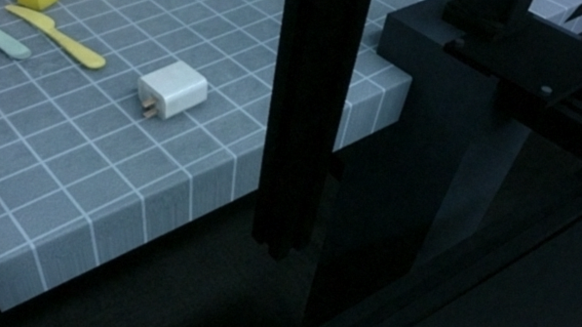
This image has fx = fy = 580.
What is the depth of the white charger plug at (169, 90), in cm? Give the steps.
True size ≈ 6.5 cm
Opposite edges: (142, 102), (203, 77)
Size in pixels = √((203 − 142)² + (102 − 77)²) = 66 px
Distance = focal length × true size / size in pixels = 580 × 6.5 / 66 = 57.1 cm
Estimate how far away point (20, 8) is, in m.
0.679
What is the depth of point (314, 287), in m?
0.958
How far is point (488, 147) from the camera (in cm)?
63.3
